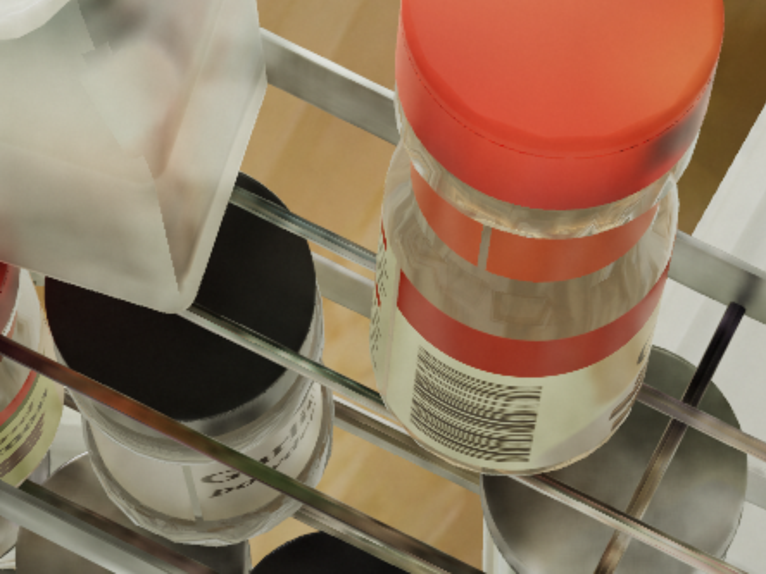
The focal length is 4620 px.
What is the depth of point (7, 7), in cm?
60.8
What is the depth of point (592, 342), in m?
0.679
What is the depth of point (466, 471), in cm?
85.7
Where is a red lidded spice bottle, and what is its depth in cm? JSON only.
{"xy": [494, 283], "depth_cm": 66.7}
